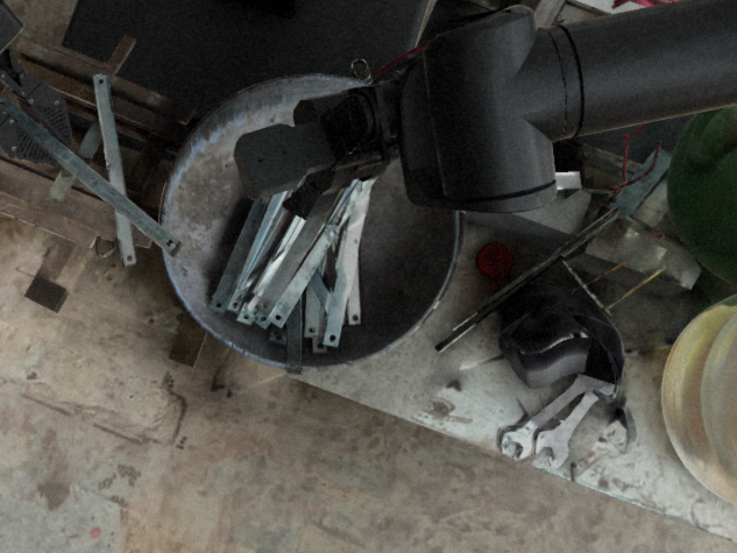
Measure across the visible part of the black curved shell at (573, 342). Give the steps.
True span ≈ 14.7 cm
Edge pixels: (499, 329), (623, 351)
Span in the image = √((623 − 499)² + (351 − 329)²) = 126 px
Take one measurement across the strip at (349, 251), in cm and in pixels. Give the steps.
True span ≈ 17.5 cm
Edge pixels: (330, 345), (361, 199)
Span in the image = √((361 − 330)² + (345 − 199)²) = 149 px
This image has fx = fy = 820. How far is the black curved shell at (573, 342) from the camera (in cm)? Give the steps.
Distance from the camera = focal length × true span / span in the image = 820 × 14.7 / 126 = 95.7 cm
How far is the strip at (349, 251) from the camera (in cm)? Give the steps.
Distance from the camera = focal length × true span / span in the image = 820 × 17.5 / 149 = 96.3 cm
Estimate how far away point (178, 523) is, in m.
1.59
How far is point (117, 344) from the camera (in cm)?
163.4
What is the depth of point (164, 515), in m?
1.59
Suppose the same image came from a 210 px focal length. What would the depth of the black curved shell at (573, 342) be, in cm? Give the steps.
Distance from the camera = focal length × true span / span in the image = 210 × 14.7 / 126 = 24.5 cm
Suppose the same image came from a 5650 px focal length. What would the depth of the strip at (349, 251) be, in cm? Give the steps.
Distance from the camera = focal length × true span / span in the image = 5650 × 17.5 / 149 = 663.6 cm
